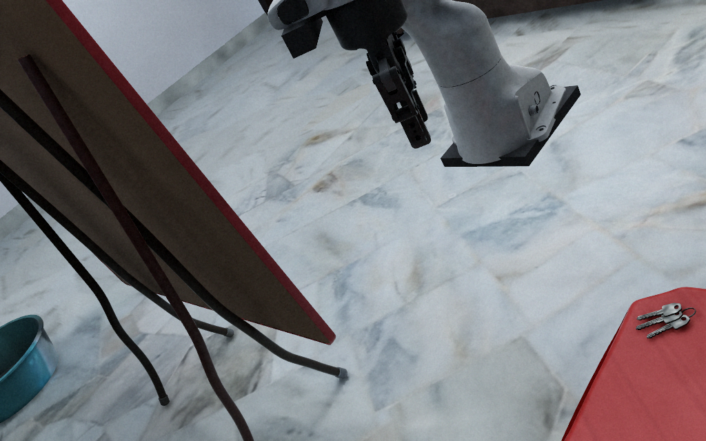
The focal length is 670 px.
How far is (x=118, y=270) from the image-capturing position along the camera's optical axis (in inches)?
64.29

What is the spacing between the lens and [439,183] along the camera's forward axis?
79.94 inches

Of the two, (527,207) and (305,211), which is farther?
(305,211)

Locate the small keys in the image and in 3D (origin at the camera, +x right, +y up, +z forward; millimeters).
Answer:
[673,319], at (330, -102, 686)

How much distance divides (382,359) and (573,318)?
17.20 inches

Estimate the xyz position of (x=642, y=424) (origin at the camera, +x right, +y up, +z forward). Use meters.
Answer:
(0.269, -0.189, 0.617)

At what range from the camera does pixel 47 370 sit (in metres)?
2.199

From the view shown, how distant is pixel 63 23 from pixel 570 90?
800 millimetres

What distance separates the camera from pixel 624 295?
134.6cm

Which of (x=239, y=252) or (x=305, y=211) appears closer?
(x=239, y=252)

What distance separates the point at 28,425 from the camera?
2035 mm

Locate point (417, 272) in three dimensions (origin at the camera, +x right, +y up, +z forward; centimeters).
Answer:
(16.7, -13.5, 172.9)

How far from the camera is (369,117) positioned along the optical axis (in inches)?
106.10

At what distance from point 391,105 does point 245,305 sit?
828 mm

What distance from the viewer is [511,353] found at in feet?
4.473

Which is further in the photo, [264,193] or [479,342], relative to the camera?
[264,193]

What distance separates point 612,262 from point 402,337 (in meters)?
0.495

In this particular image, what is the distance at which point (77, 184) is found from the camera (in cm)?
142.8

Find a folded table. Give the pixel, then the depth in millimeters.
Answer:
(138, 202), 1279 millimeters
